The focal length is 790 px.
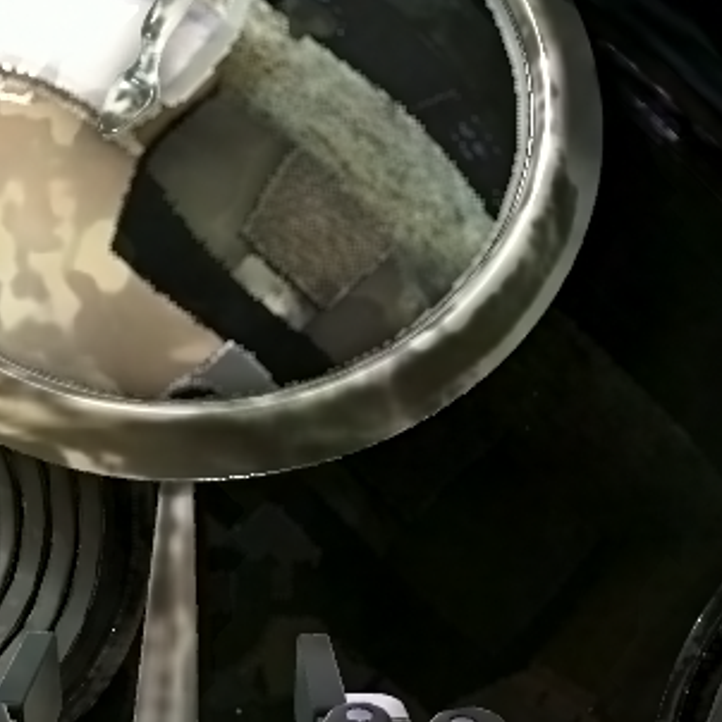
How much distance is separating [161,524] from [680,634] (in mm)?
241

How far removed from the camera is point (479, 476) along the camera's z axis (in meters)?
0.322

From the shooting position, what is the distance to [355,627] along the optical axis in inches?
11.86

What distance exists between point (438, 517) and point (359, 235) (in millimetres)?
121

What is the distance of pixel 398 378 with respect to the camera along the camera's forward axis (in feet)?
0.842

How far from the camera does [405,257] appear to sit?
27.0 cm

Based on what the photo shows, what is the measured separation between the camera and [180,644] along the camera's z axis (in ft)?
0.723

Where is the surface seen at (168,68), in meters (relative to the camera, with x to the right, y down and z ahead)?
(-0.063, -0.103, 0.255)

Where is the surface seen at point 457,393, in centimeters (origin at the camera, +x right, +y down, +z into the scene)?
(3.2, 1.0, 26.0)

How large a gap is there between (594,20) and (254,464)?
0.282 meters

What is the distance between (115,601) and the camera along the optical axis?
0.286 metres

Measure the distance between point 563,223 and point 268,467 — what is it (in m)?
0.137

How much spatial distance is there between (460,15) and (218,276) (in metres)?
0.146

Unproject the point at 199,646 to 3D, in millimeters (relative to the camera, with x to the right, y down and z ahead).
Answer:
(-62, 112, 289)

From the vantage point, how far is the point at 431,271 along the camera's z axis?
273mm

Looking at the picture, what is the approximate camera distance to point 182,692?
0.700 ft

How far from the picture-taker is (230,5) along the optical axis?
26.4cm
